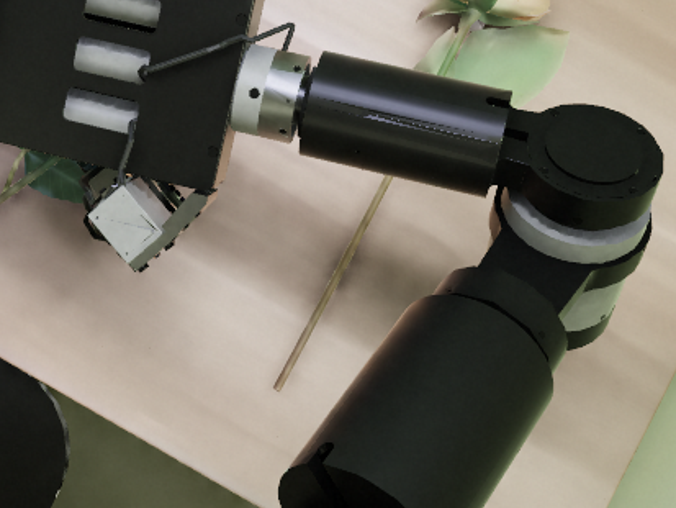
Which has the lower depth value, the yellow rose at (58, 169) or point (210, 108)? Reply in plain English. Closer: point (210, 108)
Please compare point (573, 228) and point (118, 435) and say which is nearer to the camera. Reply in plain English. I'd say point (573, 228).
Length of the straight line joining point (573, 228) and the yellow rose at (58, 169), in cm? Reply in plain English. Close to 30.9 cm.
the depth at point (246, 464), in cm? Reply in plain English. The camera is 89.8 cm from point (246, 464).
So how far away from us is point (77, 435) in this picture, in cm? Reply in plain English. I'd say 161.6 cm.
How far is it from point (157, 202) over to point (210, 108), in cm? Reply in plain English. Approximately 6.0 cm.
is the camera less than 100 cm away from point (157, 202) yes
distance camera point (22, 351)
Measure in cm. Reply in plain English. 88.5 cm or so.
